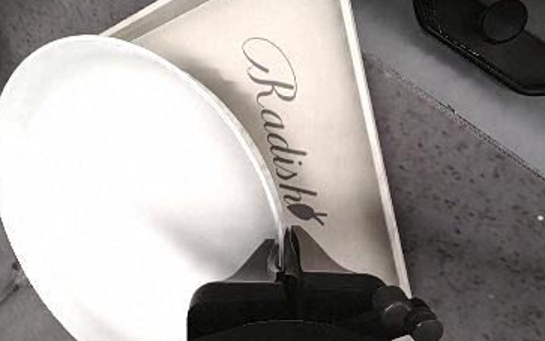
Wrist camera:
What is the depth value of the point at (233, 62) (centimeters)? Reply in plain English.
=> I'd estimate 18.4 cm.
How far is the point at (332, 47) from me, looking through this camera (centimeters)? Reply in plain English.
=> About 16.1 cm from the camera.
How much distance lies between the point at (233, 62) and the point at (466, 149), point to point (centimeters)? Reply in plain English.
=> I'd say 12.2 cm.
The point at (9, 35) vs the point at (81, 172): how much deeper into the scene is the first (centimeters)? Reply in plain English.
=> By about 6.8 cm.
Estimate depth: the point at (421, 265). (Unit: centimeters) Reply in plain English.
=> Close to 16.7 cm.
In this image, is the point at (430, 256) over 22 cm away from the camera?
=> No.
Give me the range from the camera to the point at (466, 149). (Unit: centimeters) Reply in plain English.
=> I'd say 14.8 cm.
